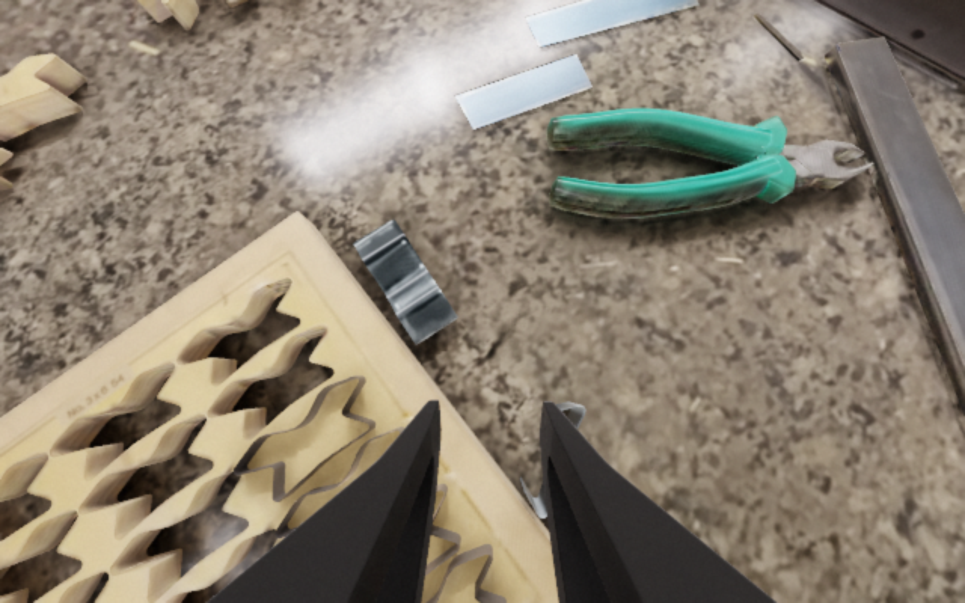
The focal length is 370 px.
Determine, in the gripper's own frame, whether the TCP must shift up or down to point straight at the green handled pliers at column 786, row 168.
up

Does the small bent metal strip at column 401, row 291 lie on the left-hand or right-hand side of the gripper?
left

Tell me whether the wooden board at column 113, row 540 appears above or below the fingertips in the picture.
below

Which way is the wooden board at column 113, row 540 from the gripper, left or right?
left

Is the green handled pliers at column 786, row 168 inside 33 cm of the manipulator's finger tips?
yes

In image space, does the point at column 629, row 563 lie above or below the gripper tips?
below

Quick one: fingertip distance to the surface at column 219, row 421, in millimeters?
about 128 mm

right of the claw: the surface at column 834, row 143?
yes

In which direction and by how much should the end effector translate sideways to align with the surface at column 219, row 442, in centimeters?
left by 11.6 cm

